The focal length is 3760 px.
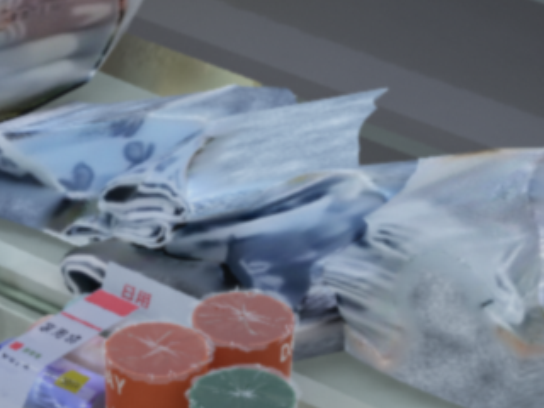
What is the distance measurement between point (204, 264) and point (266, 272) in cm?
6.4

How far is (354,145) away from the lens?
301.9 centimetres

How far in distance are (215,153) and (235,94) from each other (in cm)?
22.1

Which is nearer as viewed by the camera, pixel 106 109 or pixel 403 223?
pixel 403 223

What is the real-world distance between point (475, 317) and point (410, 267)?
6.5 cm

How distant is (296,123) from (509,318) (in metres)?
0.295

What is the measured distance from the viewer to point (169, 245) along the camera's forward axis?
116.33 inches

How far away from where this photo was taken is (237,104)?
3162mm

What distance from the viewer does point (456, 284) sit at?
2.868m

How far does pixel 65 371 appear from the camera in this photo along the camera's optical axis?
2.829 m

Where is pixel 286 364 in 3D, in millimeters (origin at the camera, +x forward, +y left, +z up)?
(2812, -11, -120)

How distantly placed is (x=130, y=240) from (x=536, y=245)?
13.32 inches

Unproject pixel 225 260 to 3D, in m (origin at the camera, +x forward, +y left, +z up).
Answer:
(2.955, 0.037, -0.045)

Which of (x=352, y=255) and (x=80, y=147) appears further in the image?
(x=80, y=147)

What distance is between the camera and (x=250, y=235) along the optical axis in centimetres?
293.7

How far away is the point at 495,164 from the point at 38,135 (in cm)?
40.9

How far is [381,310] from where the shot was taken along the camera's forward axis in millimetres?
2894

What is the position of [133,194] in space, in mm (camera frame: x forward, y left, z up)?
(3010, 111, 7)

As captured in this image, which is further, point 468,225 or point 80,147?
point 80,147

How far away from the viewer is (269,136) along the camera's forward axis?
3010 millimetres

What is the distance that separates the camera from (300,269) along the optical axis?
114.38 inches
